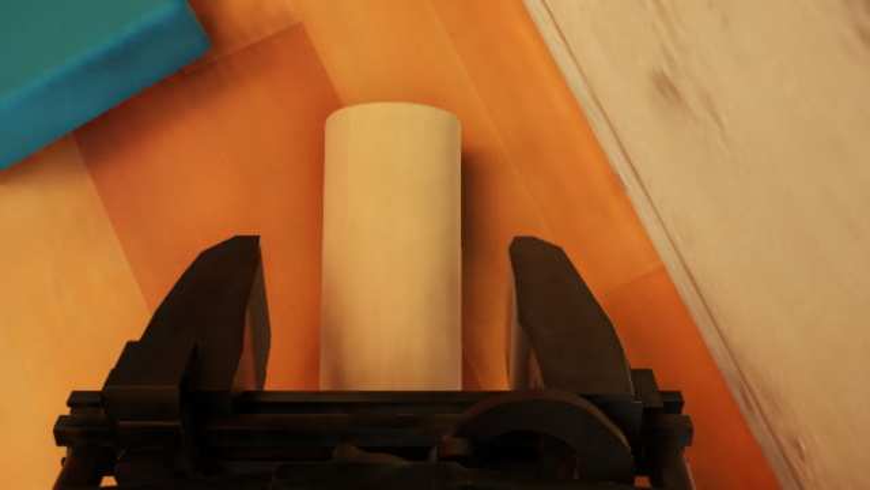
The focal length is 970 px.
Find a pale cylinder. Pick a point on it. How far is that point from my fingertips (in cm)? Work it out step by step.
Where the fingertips would meet: pixel (390, 288), depth ≈ 19.3 cm
Pale cylinder: pixel (412, 321), depth ≈ 18.9 cm
Forward = object depth − fingertip depth = 18.9 − 19.3 = -0.4 cm
Right of the fingertips ≈ 0.4 cm
Down from the fingertips ≈ 0.6 cm
Straight-line distance = √(forward² + right² + down²) = √((-0.4)² + 0.4² + 0.6²) = 0.8 cm
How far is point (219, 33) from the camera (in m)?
0.230
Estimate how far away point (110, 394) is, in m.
0.145
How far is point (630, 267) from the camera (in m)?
0.220
